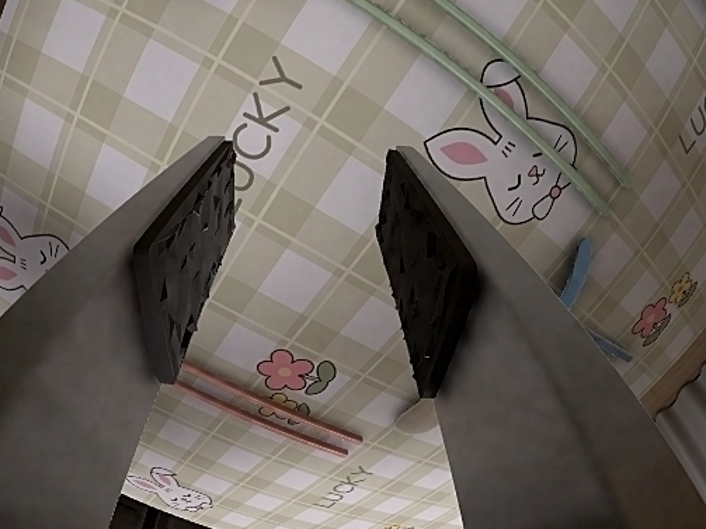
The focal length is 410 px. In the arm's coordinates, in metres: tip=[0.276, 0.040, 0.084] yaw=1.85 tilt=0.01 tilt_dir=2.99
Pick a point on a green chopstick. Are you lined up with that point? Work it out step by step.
Green chopstick: at (489, 98)
Spot straight below the gripper: (310, 111)
Error right in the picture ≈ 0.092 m
Error up in the picture ≈ 0.017 m
Picture right, in the arm's axes = (cos(yaw), sin(yaw)) = (cos(1.85), sin(1.85)) = (-0.276, 0.961)
Picture up, in the arm's axes = (-sin(yaw), cos(yaw)) = (-0.961, -0.276)
Move = error right · picture right + error up · picture up = 0.092 · (-0.276, 0.961) + 0.017 · (-0.961, -0.276) = (-0.042, 0.084) m
New position = tip + move = (0.276, 0.040) + (-0.042, 0.084) = (0.234, 0.124) m
Length of the move = √((-0.042)² + 0.084²) = 0.094 m
Lined up (within 0.02 m)? 0.094 ≥ 0.02, so no
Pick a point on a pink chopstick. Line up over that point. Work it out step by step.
Pink chopstick: at (204, 375)
Spot straight below the gripper: (310, 111)
Error right in the picture ≈ -0.066 m
Error up in the picture ≈ -0.182 m
Picture right, in the arm's axes = (cos(yaw), sin(yaw)) = (cos(1.85), sin(1.85)) = (-0.276, 0.961)
Picture up, in the arm's axes = (-sin(yaw), cos(yaw)) = (-0.961, -0.276)
Move = error right · picture right + error up · picture up = -0.066 · (-0.276, 0.961) + (-0.182) · (-0.961, -0.276) = (0.193, -0.013) m
New position = tip + move = (0.276, 0.040) + (0.193, -0.013) = (0.469, 0.027) m
Length of the move = √(0.193² + (-0.013)²) = 0.193 m
Lined up before the move (within 0.02 m)? 0.193 ≥ 0.02, so no
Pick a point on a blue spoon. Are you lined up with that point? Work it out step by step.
Blue spoon: at (583, 244)
Spot straight below the gripper: (310, 111)
Error right in the picture ≈ 0.182 m
Error up in the picture ≈ -0.064 m
Picture right, in the arm's axes = (cos(yaw), sin(yaw)) = (cos(1.85), sin(1.85)) = (-0.276, 0.961)
Picture up, in the arm's axes = (-sin(yaw), cos(yaw)) = (-0.961, -0.276)
Move = error right · picture right + error up · picture up = 0.182 · (-0.276, 0.961) + (-0.064) · (-0.961, -0.276) = (0.011, 0.193) m
New position = tip + move = (0.276, 0.040) + (0.011, 0.193) = (0.287, 0.233) m
Length of the move = √(0.011² + 0.193²) = 0.193 m
Lined up (within 0.02 m)? 0.193 ≥ 0.02, so no
